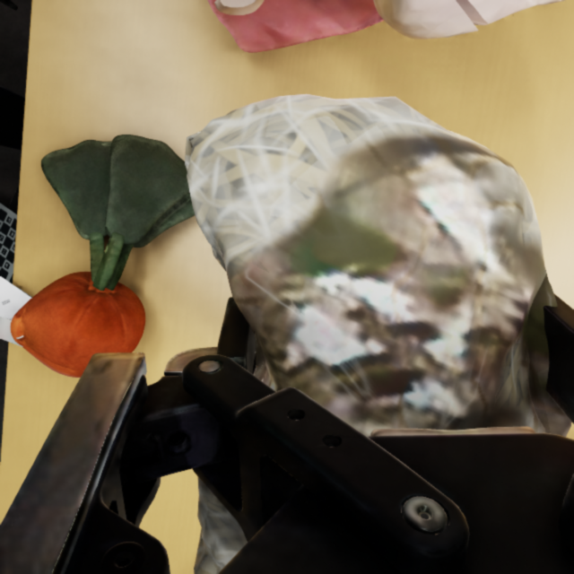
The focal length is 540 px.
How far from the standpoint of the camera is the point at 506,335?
0.135 m

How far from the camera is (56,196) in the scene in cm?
42.8

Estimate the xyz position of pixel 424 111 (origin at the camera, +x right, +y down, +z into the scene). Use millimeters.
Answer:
(109, -139, 431)

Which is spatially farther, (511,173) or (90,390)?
(511,173)

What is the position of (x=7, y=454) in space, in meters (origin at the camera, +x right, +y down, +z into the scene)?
(-0.234, 0.140, 0.455)

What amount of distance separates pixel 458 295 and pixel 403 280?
0.052 feet

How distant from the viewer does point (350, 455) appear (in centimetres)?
8.3

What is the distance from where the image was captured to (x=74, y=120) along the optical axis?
42.1 centimetres

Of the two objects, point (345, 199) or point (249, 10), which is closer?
point (345, 199)

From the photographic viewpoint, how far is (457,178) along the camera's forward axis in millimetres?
135

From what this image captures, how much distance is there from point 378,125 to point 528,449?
0.083 m

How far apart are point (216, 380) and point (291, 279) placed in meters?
0.033

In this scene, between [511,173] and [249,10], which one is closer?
[511,173]

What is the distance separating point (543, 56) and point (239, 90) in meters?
0.241

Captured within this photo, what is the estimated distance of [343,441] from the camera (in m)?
0.086

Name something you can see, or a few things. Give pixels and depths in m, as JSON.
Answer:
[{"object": "plush vegetable toy", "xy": [115, 172], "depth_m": 0.402}]

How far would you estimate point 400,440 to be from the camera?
0.316ft

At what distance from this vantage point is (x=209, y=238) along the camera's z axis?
14.2 cm
